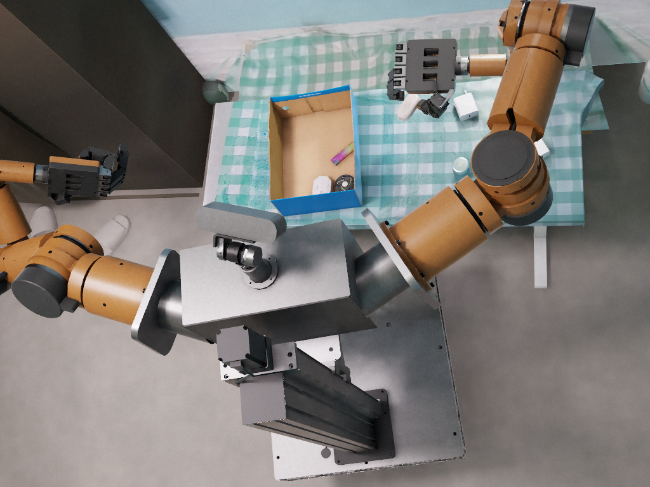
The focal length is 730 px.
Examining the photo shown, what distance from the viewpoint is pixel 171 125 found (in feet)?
8.823

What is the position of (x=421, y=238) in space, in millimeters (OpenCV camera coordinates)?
(183, -9, 1400)

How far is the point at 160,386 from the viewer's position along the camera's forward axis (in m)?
2.701

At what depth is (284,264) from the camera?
140.2 centimetres

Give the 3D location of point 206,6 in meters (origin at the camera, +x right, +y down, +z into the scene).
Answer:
(-0.404, -0.809, 2.505)

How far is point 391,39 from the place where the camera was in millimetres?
2496

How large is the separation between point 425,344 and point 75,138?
4.666 feet

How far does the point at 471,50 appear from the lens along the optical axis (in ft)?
7.964

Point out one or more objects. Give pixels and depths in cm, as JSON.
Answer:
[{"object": "white charger", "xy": [466, 108], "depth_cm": 196.2}, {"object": "cardboard box", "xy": [298, 147], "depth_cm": 208.5}]

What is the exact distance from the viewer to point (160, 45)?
103.31 inches

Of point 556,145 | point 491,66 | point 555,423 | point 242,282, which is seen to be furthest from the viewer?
point 555,423

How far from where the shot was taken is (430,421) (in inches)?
79.33

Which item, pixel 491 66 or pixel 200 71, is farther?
pixel 200 71

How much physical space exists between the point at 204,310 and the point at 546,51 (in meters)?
0.811

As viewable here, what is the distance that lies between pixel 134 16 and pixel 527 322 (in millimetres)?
1663

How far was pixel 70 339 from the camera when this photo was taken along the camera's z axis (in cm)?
286.2

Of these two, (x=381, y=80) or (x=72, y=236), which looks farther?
(x=381, y=80)

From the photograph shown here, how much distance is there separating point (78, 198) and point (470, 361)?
1.737 meters
